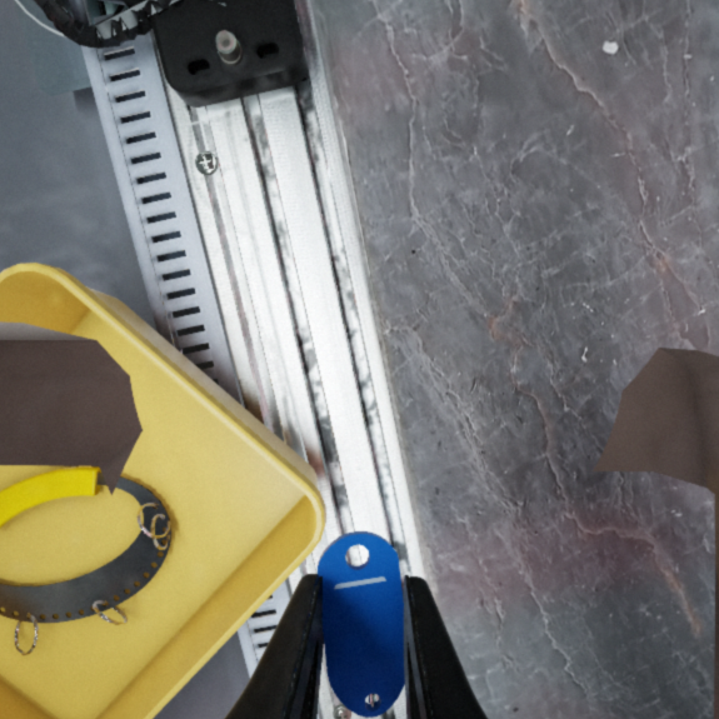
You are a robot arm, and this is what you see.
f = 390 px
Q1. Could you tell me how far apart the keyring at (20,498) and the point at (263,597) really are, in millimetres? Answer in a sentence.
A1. The Euclidean distance from the keyring at (20,498) to the point at (263,597) measures 165 mm.

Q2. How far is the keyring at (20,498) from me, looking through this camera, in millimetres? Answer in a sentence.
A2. The camera sees the keyring at (20,498) at a depth of 236 mm.

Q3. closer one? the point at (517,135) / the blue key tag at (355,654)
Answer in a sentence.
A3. Checking the point at (517,135) against the blue key tag at (355,654), the one with less depth is the blue key tag at (355,654).

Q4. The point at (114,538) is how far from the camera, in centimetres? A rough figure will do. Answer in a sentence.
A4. The range from the camera to the point at (114,538) is 24 cm.

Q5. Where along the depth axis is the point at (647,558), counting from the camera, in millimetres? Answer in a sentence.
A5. In this image, the depth of the point at (647,558) is roughly 234 mm.

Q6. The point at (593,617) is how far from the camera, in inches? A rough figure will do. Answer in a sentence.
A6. The distance from the camera to the point at (593,617) is 9 in.

